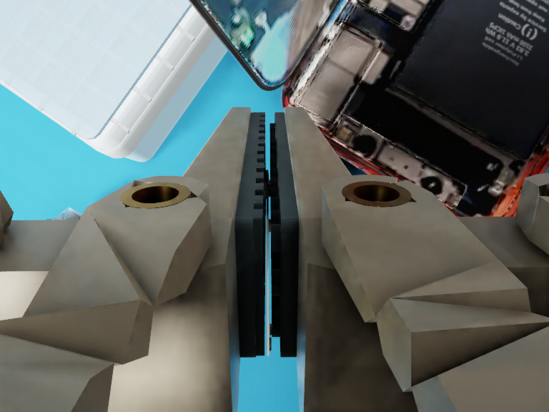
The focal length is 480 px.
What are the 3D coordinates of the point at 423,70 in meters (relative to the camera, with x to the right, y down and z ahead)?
(0.042, -0.038, 0.136)

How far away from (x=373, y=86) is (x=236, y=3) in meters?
0.051

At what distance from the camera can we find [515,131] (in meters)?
0.134

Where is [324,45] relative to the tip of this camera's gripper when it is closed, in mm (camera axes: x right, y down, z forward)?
(16, -36, 37)

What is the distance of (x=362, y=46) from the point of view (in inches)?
5.39

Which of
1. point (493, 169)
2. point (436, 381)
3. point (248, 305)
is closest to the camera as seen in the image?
point (436, 381)

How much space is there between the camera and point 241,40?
0.111 m

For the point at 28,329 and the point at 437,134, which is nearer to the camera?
the point at 28,329

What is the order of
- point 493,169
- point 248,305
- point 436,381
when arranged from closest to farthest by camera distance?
1. point 436,381
2. point 248,305
3. point 493,169

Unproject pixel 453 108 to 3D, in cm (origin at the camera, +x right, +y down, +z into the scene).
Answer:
(5.0, -2.7, 13.5)

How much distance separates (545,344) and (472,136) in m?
0.123

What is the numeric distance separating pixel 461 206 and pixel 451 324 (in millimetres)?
117

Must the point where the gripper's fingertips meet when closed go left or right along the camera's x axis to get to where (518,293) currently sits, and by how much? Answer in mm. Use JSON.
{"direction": "right", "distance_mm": 16}

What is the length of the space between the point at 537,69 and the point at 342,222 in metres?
0.125

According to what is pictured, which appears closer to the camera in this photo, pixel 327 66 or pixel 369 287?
pixel 369 287

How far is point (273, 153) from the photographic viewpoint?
0.080 m

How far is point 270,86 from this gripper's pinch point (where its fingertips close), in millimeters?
34

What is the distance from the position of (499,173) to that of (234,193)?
0.342 feet

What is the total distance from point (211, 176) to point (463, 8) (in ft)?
0.363

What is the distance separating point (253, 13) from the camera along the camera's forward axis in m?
0.110

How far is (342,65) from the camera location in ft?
0.449

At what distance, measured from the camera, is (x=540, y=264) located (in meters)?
0.040

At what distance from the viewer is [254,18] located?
0.364 ft

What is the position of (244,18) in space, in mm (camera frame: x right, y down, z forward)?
(-7, -42, 108)

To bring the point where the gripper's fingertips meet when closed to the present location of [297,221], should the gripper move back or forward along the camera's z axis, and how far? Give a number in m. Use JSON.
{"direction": "back", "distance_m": 0.051}

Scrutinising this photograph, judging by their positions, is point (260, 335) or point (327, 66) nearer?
point (260, 335)

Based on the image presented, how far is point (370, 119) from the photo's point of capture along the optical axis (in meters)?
0.138
